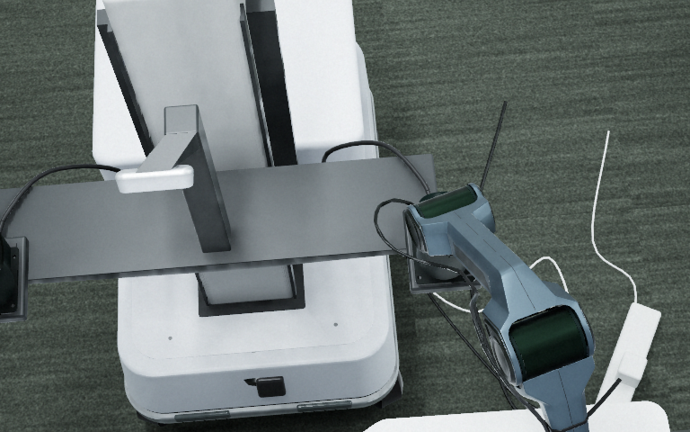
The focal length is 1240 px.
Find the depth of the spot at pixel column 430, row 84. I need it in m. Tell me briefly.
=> It's roughly 2.88 m from the lens.
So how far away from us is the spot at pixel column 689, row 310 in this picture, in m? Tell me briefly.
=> Roughly 2.60 m.
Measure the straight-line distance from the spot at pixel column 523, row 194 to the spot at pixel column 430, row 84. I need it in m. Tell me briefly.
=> That's roughly 0.35 m.
